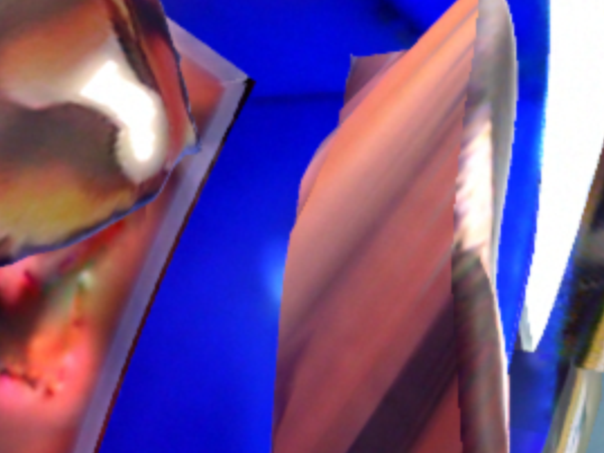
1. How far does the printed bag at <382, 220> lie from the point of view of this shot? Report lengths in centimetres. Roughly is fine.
10
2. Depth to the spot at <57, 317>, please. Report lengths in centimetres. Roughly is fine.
30
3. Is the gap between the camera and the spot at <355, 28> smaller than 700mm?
Yes.
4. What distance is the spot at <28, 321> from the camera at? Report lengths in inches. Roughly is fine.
11
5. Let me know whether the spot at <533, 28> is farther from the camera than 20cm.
Yes.
